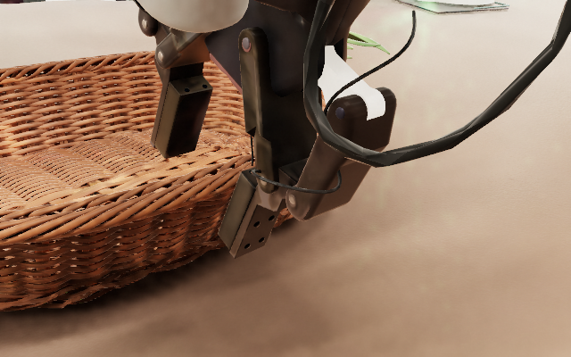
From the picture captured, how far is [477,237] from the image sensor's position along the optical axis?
16.25 inches

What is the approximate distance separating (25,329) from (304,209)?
167 mm

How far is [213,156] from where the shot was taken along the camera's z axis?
462 millimetres

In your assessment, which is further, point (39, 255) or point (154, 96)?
point (154, 96)

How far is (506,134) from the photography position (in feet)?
1.906

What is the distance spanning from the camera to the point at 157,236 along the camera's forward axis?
0.329 metres

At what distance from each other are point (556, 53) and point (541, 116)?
0.481 m

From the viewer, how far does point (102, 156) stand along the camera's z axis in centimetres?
45.0

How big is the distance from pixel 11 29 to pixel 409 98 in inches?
21.10

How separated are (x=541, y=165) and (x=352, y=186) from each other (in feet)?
1.093

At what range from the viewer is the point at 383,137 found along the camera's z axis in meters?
0.231

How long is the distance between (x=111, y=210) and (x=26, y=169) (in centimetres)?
18.4

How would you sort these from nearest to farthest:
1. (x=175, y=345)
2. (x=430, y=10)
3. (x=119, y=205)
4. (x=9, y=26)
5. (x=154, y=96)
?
(x=119, y=205), (x=175, y=345), (x=154, y=96), (x=9, y=26), (x=430, y=10)

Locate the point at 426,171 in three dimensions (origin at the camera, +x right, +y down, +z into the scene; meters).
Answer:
(0.115, -0.005, 0.499)

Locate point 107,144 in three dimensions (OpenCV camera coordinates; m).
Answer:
(-0.138, -0.027, 0.477)

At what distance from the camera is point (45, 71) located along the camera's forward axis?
472mm

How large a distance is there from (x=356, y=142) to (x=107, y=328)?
174 millimetres

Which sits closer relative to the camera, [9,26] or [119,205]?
[119,205]

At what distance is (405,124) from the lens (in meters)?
0.589

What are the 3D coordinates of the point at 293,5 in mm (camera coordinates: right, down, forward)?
(3, -58, 209)

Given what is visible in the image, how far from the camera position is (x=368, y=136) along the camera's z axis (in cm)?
22.5

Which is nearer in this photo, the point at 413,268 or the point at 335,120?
the point at 335,120

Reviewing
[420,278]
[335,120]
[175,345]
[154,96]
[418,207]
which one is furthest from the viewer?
[154,96]
